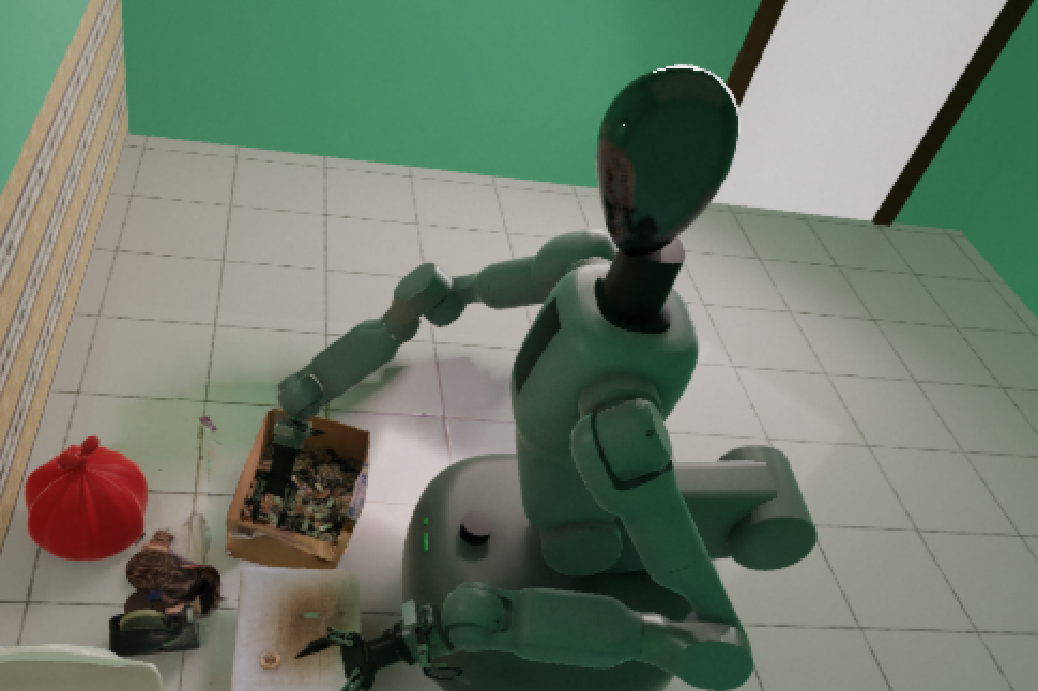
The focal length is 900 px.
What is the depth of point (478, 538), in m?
1.686
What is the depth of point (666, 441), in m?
1.215
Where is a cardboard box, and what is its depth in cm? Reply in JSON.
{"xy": [326, 555], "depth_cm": 186.4}
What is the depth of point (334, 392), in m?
1.844
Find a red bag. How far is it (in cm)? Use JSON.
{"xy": [103, 508], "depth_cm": 178.5}
